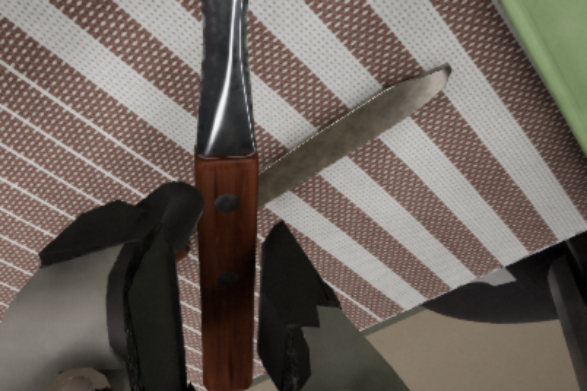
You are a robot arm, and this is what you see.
Q: Estimate the left/right move needed to align the gripper with the table knife @ (384, 114). Measure in centimeters.
A: 4.8 right
